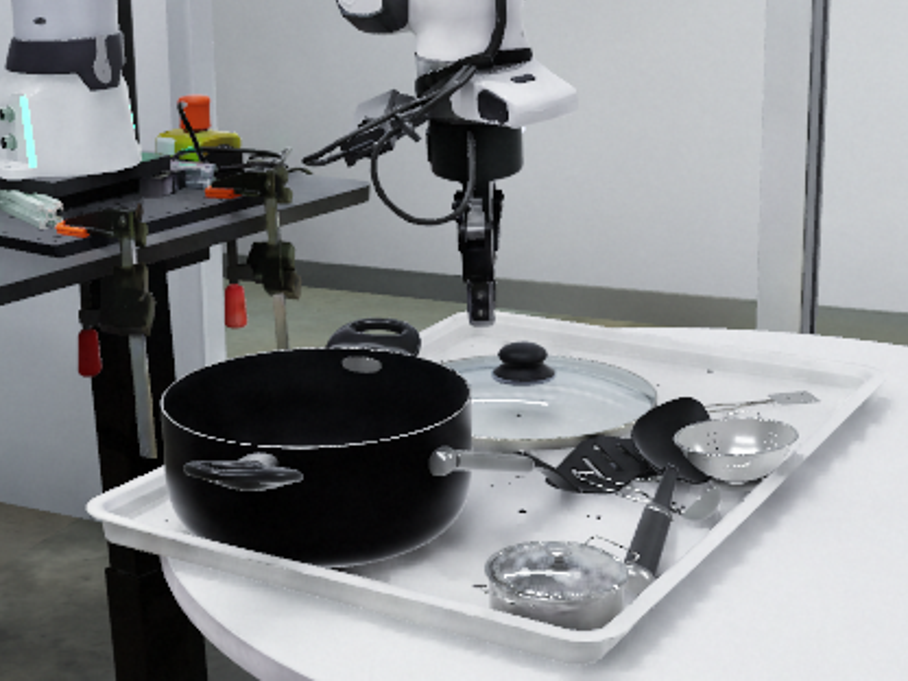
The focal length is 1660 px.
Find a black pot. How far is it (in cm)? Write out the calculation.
Position in the image: (306, 472)
Opposite edges: (170, 500), (471, 409)
Span in the image = sqrt((471 - 170)^2 + (500 - 409)^2) = 314 px
Physical span ≈ 23.8 cm
Depth = focal length * physical span / span in the image = 1660 * 23.8 / 314 = 125.8 cm
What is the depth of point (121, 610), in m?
1.793
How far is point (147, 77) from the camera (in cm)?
291.1
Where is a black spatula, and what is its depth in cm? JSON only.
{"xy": [529, 461], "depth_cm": 127.5}
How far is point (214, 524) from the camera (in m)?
1.233
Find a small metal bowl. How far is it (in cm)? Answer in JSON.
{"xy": [734, 461], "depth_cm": 130.6}
